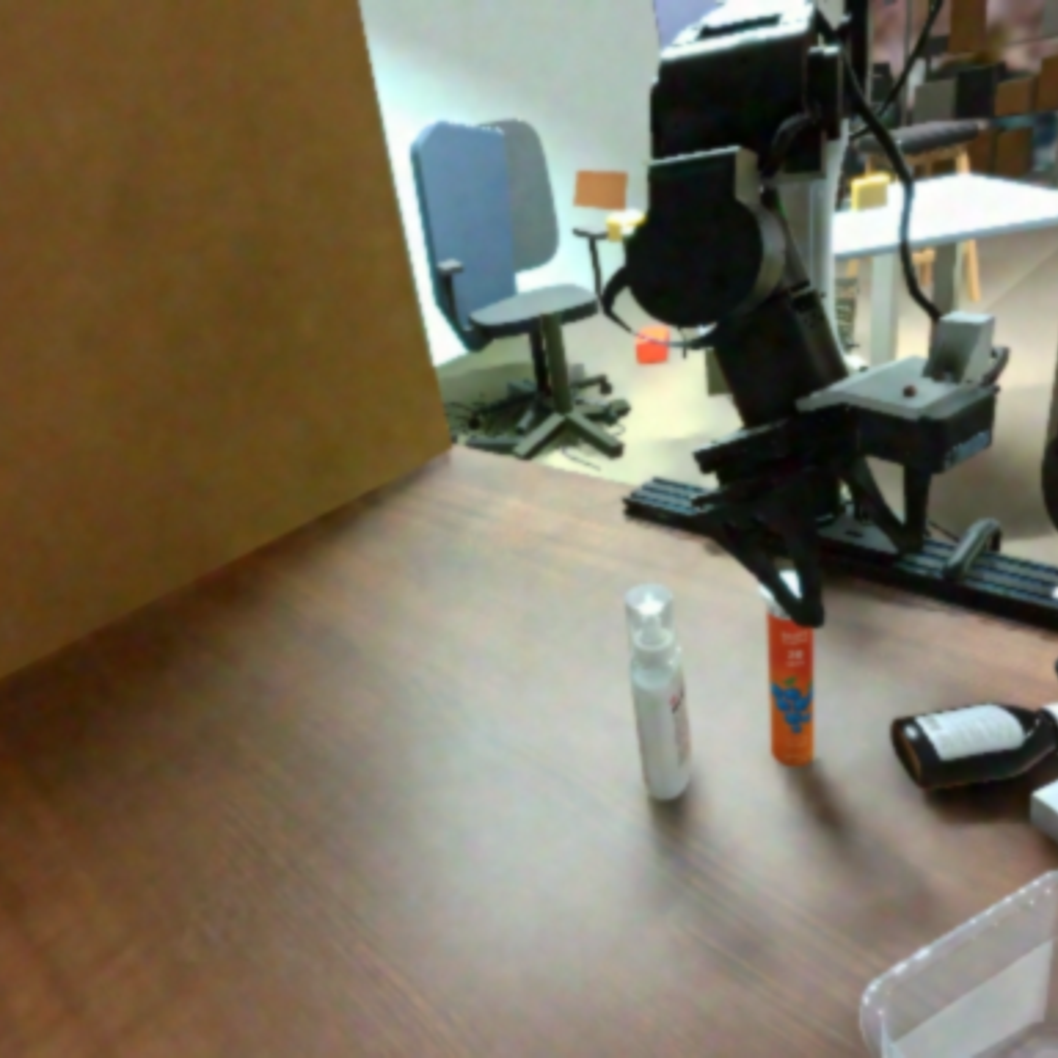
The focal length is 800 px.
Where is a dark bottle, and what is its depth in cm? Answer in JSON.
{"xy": [1009, 750], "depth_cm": 48.7}
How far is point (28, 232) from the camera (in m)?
0.745
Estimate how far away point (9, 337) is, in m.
0.756
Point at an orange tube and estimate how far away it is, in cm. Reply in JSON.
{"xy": [794, 676], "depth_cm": 50.4}
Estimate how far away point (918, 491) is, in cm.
41.9
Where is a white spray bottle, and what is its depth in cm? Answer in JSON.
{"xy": [654, 731], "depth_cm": 50.4}
